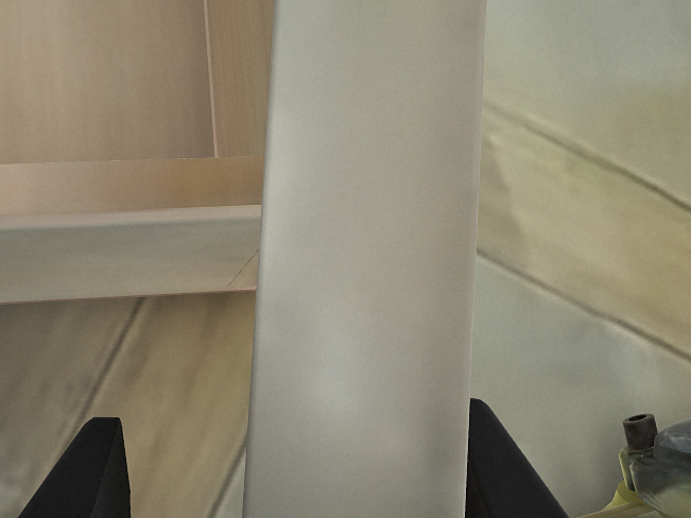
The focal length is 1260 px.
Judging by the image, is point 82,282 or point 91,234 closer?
point 91,234

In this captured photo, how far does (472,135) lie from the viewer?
0.093 m

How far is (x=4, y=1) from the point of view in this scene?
1.036 ft

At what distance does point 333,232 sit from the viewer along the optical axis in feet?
0.308

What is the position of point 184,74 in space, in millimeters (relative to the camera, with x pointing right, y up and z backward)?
(-42, 47, -323)

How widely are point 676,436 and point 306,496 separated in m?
0.215

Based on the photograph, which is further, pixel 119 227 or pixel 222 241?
pixel 222 241

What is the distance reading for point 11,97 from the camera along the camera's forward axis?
312 mm

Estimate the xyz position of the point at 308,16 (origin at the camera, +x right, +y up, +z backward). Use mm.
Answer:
(-3, 19, -96)

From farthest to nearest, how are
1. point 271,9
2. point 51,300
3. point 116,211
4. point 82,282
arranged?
1. point 51,300
2. point 82,282
3. point 271,9
4. point 116,211

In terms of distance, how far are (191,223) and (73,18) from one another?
0.112 meters

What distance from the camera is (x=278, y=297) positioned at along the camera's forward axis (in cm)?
9.4

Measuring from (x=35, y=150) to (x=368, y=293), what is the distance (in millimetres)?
234

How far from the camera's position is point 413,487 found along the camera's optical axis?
9.0 centimetres

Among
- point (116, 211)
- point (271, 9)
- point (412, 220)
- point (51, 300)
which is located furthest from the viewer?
point (51, 300)

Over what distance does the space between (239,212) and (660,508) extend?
0.127 m

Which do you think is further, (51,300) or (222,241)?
(51,300)

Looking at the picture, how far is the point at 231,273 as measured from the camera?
0.289 m

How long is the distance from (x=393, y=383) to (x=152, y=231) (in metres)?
0.149

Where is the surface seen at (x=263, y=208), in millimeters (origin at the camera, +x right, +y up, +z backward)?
(-6, 4, -95)

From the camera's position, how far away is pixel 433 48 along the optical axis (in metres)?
0.094

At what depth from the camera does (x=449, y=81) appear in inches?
3.69
